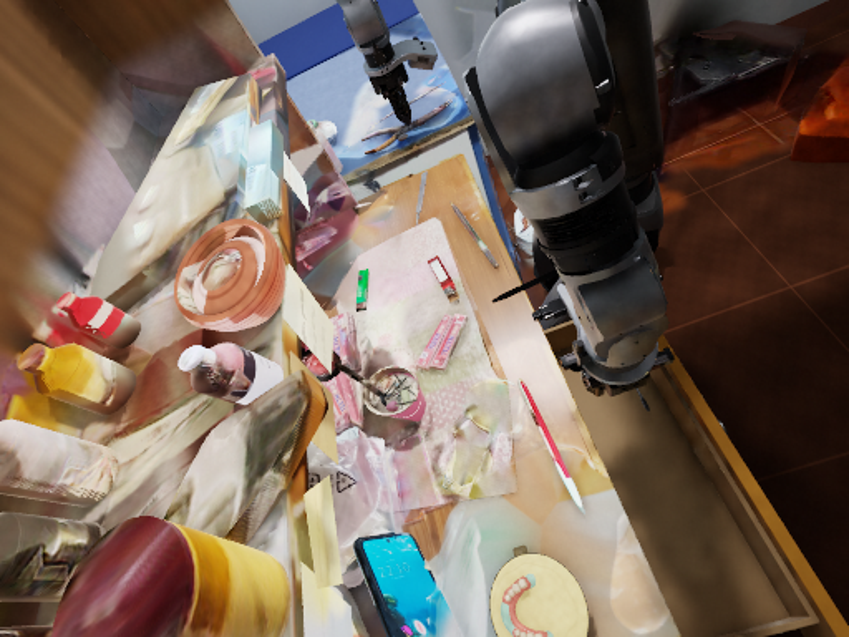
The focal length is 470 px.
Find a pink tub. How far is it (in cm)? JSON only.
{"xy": [378, 389], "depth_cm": 59.6}
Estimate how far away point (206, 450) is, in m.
0.300
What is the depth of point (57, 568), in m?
0.276
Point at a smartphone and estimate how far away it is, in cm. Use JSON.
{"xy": [383, 558], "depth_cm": 45.5}
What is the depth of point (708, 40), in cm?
160.1
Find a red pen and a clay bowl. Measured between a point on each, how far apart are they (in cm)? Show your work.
Red pen: at (567, 483), depth ≈ 48.9 cm
Clay bowl: at (246, 266), depth ≈ 35.2 cm
Offset across the image ≈ 35.4 cm
Depth offset = 48.9 − 35.2 = 13.7 cm
Total distance = √(offset across the image² + depth offset²) = √(35.4² + 13.7²) = 38.0 cm
